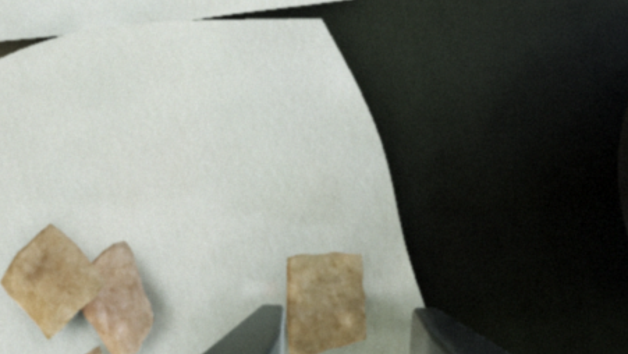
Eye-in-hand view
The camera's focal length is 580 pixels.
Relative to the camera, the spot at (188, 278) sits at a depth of 138 millimeters.
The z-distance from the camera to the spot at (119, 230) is 138 millimeters.
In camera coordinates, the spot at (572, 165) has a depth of 142 millimeters.
